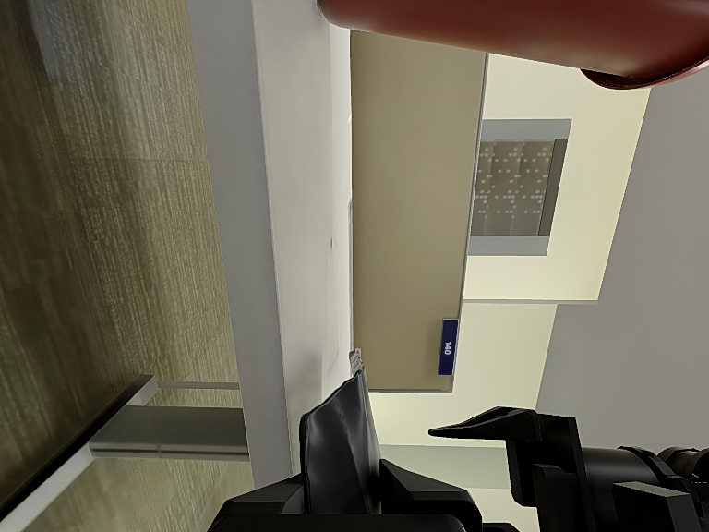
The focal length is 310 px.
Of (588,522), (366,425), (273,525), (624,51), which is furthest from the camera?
(624,51)

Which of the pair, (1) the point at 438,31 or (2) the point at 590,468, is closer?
(2) the point at 590,468

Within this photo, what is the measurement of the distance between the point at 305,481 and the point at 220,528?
0.126ft

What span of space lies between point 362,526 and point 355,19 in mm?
317

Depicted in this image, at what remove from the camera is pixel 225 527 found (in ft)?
0.276

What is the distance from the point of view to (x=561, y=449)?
0.236 meters

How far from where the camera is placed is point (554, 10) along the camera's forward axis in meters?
0.214

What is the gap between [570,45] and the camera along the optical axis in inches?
9.59

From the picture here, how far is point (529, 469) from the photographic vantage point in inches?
10.13

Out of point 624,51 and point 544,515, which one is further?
point 624,51

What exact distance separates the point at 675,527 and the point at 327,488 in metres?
0.168

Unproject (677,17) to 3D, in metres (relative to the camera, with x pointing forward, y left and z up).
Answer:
(0.205, -0.210, 0.162)

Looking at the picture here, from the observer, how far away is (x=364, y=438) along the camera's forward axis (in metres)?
0.148

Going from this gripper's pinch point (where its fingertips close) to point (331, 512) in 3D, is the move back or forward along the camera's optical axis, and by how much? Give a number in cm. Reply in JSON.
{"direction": "back", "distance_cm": 3.7}

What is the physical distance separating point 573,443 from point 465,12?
318 mm

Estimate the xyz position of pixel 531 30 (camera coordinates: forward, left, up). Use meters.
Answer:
(0.234, -0.131, 0.175)

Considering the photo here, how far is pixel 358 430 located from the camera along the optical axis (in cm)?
14.5

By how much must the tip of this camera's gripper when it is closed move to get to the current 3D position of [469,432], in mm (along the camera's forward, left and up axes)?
(80, -90, -21)

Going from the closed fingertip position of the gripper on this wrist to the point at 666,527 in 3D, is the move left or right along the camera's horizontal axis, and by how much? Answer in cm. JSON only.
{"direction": "right", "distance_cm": 15.2}

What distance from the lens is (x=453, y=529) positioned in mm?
83

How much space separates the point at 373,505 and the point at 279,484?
0.054 m

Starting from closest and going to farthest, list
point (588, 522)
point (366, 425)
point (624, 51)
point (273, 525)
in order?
point (273, 525)
point (366, 425)
point (588, 522)
point (624, 51)

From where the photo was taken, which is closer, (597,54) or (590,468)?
(590,468)

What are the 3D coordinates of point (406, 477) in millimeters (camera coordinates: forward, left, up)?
(112, -19, -76)

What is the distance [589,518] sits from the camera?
208 mm

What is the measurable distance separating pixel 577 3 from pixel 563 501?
1.088 feet

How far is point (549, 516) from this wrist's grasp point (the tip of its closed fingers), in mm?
156
